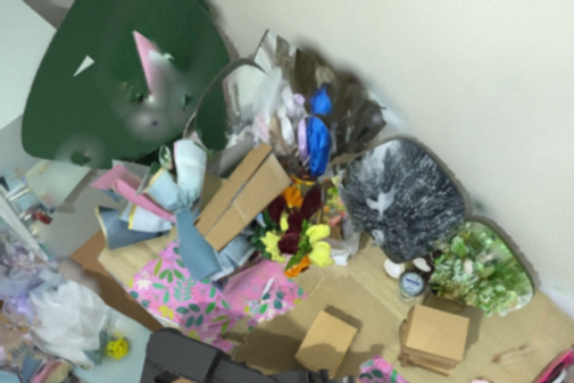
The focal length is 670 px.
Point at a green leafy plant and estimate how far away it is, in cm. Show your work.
Pixel: (484, 258)
Edge pixels: (445, 234), (505, 314)
Apparent span = √((505 − 445)² + (314 − 234)²) = 100 px
Physical span ≈ 26.2 cm
Depth = focal length × physical span ÷ apparent span = 670 × 26.2 ÷ 100 = 175.5 cm
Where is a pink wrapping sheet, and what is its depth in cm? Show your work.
Pixel: (243, 286)
Edge pixels: (243, 271), (260, 294)
Apparent span = √((260 − 243)² + (294 − 271)²) = 29 px
Physical span ≈ 8.3 cm
Depth = focal length × physical span ÷ apparent span = 670 × 8.3 ÷ 29 = 191.8 cm
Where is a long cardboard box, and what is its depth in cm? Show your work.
Pixel: (266, 182)
Edge pixels: (201, 236), (277, 160)
Apparent span = √((277 − 201)² + (236 − 160)²) = 107 px
Physical span ≈ 27.4 cm
Depth = focal length × physical span ÷ apparent span = 670 × 27.4 ÷ 107 = 171.6 cm
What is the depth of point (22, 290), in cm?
227.1
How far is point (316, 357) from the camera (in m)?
1.72
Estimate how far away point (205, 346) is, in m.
1.49
